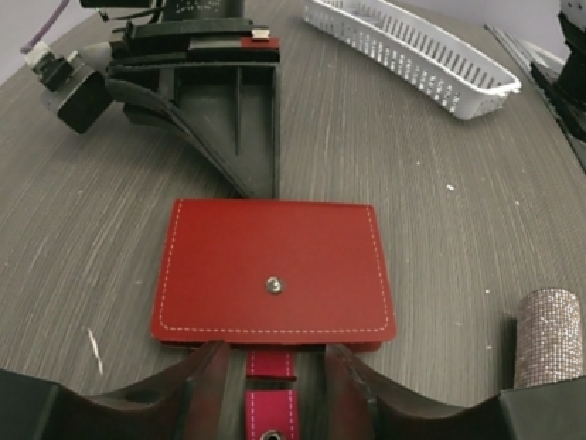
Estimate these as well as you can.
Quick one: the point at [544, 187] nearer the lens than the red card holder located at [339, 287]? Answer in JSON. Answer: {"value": false}
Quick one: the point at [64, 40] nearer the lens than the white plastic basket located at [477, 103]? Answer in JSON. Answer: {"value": false}
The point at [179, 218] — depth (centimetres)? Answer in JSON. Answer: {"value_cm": 16.2}
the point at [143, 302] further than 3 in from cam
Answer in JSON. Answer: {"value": true}
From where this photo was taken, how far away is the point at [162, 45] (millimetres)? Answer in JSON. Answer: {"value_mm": 178}
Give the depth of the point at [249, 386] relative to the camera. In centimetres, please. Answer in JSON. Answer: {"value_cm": 13.5}
